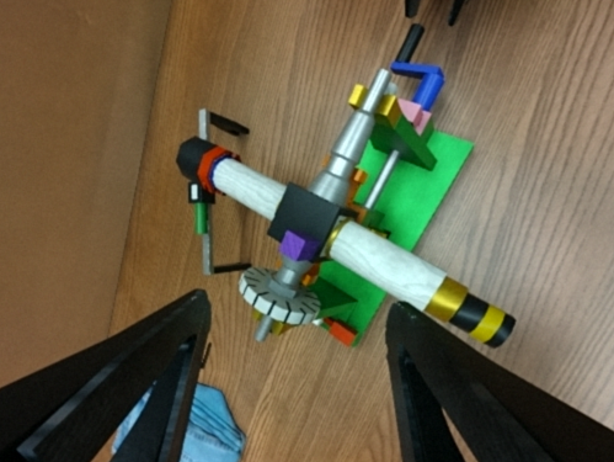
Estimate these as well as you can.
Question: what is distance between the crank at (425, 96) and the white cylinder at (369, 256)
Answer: About 18.1 cm.

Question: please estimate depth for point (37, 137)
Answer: About 40.6 cm.

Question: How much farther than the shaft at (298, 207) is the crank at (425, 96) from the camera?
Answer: About 8.4 cm.

